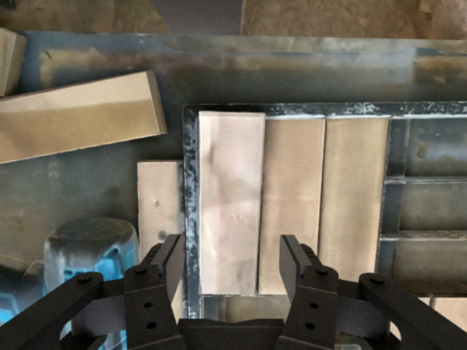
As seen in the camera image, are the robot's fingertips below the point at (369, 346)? No.
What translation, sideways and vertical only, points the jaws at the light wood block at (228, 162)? Left by 0.2 centimeters / up by 4.1 centimeters.
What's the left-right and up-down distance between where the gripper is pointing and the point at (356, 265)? Right by 10.1 centimeters / down by 4.5 centimeters.
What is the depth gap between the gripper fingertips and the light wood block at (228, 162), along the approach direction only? 6.3 centimeters.
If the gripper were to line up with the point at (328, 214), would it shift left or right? Right.
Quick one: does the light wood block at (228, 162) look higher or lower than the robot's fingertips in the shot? Higher.
